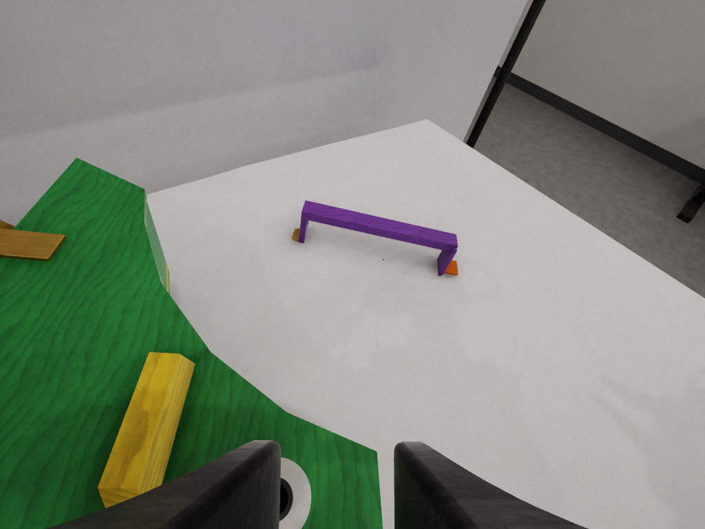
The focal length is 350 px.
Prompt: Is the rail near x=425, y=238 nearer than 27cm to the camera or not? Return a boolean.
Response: False

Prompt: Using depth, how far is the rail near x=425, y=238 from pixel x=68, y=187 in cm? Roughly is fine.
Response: 28

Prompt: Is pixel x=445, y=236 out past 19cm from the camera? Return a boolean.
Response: True

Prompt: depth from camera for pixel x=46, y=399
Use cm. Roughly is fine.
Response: 13

